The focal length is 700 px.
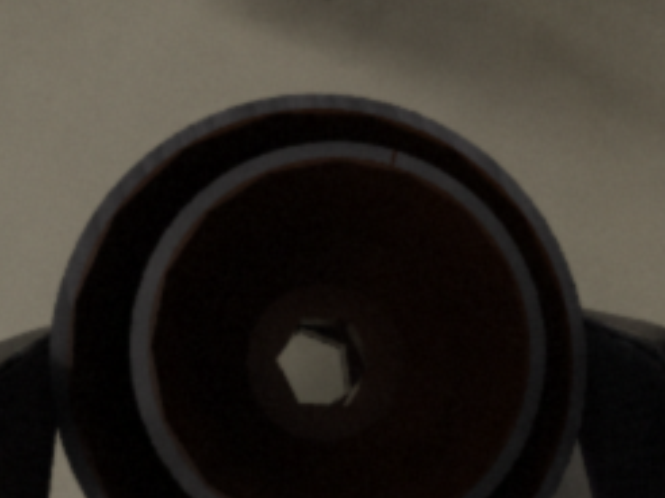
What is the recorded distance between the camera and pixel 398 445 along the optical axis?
11.1 centimetres

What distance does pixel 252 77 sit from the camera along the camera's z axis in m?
0.27

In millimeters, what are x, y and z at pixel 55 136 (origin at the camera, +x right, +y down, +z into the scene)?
(-106, -45, 254)

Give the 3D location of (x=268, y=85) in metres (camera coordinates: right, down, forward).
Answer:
(-0.024, -0.065, 0.271)

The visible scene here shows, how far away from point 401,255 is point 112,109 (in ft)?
0.60

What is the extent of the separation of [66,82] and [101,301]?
196mm

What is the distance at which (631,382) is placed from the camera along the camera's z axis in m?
0.08

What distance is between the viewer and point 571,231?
0.27 metres

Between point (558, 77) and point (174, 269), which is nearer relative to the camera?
point (174, 269)

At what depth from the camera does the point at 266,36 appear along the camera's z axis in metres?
0.28

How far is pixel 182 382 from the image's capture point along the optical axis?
9.8 cm

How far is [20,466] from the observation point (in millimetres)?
72

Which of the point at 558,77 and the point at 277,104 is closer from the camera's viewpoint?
the point at 277,104

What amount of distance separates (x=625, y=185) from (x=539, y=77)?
5.8cm

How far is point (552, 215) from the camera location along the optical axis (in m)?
0.27

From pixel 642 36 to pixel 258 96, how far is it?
0.19 metres
